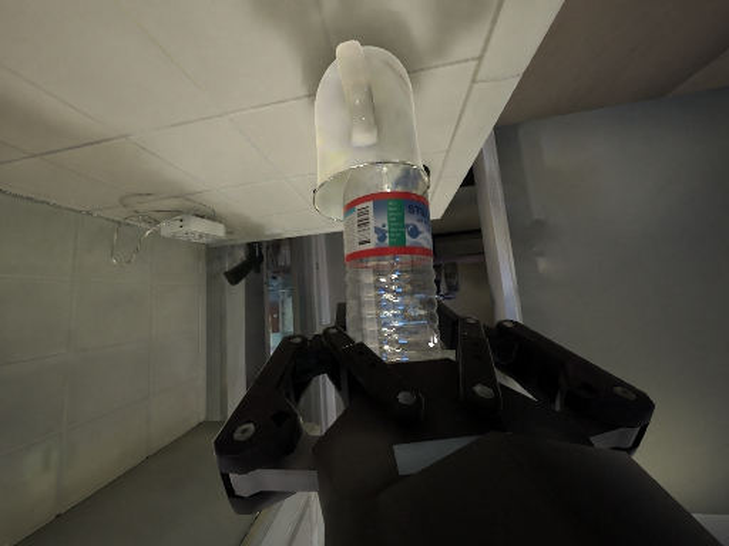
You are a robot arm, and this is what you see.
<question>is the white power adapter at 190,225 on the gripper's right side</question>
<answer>No.</answer>
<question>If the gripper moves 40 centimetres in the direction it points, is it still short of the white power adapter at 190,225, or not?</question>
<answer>No.</answer>
